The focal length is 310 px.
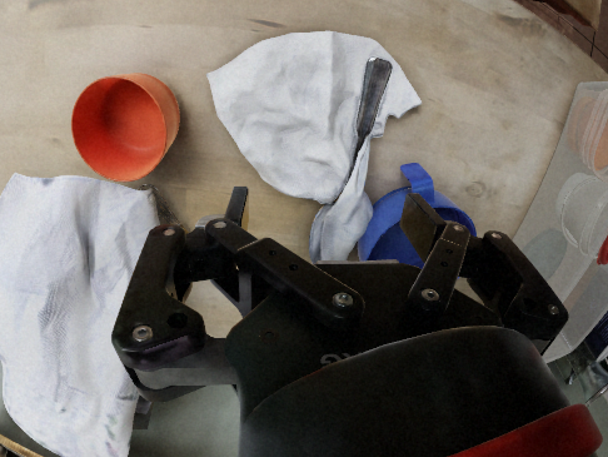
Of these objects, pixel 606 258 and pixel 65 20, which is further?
pixel 606 258

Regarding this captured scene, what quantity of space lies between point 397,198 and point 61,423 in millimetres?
368

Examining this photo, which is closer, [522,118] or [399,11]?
[399,11]

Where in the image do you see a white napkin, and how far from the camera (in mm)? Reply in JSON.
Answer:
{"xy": [318, 89], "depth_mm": 200}

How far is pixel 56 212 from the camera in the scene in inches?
6.65

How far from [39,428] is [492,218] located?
1.671ft

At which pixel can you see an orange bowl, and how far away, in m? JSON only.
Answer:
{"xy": [113, 127], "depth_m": 0.202}

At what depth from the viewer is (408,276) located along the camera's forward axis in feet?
0.322

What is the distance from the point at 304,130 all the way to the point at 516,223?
272mm

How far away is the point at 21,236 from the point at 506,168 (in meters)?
0.434

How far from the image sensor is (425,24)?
18.7cm

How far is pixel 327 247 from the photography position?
256 mm

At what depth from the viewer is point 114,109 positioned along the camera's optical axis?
0.194 meters

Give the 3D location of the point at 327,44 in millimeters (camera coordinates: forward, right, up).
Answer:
(181, 18, 123)

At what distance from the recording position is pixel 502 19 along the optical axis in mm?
183

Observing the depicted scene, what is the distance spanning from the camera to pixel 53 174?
0.728 ft

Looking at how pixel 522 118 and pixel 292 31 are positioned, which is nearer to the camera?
pixel 292 31

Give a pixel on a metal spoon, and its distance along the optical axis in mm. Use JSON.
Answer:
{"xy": [380, 70], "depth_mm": 201}

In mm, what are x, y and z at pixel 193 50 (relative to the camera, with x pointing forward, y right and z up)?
(185, -78, 127)

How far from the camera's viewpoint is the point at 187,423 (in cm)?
35.0
